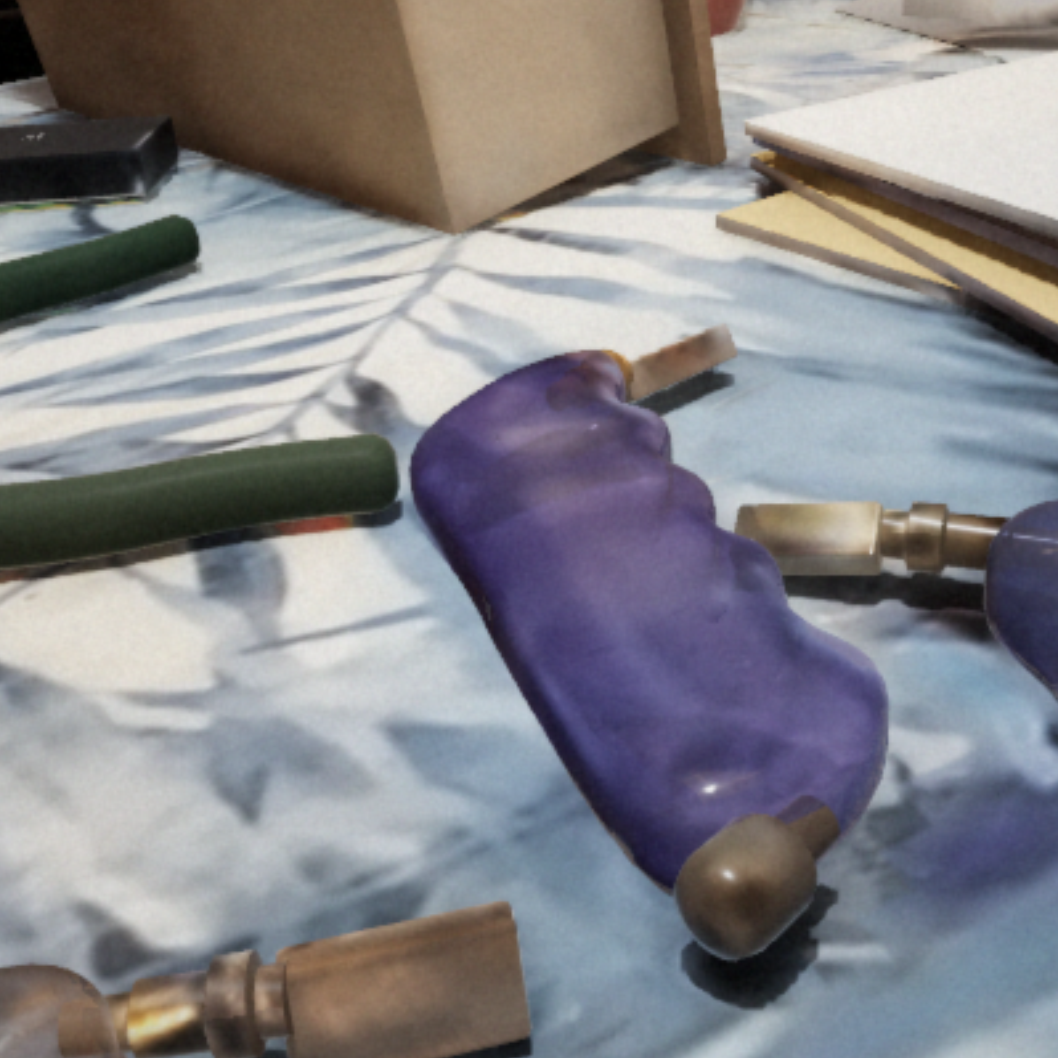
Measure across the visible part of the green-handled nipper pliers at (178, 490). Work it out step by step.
Real size ≈ 1.3 cm
Edges: (174, 459), (185, 538)
Size in the image = √((185 - 174)² + (538 - 459)²) = 80 px
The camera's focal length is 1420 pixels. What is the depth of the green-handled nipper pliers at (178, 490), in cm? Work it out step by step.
Depth = focal length × real size / size in the image = 1420 × 1.3 / 80 = 23.1 cm
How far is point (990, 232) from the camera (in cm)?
30.7
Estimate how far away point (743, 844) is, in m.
0.14
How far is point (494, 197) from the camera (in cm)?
37.8
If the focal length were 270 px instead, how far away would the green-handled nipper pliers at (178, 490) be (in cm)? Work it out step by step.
Depth = focal length × real size / size in the image = 270 × 1.3 / 80 = 4.4 cm
